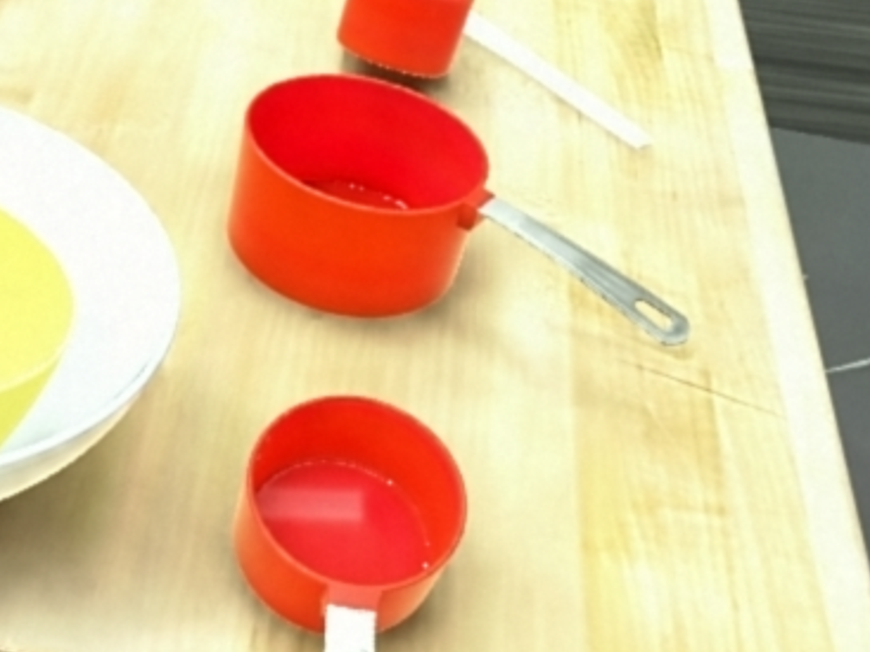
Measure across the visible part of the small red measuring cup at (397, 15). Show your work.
Physical size ≈ 5.1 cm
Edge pixels: (344, 0), (461, 33)
Size in the image = √((461 - 344)² + (33 - 0)²) = 122 px
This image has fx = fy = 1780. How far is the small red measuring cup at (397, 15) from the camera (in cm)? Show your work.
Distance = focal length · physical size / size in the image = 1780 · 5.1 / 122 = 74.4 cm
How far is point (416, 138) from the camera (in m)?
0.660
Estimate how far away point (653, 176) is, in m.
0.734
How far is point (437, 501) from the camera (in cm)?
51.1
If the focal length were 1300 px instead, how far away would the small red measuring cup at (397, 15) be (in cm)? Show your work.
Distance = focal length · physical size / size in the image = 1300 · 5.1 / 122 = 54.3 cm
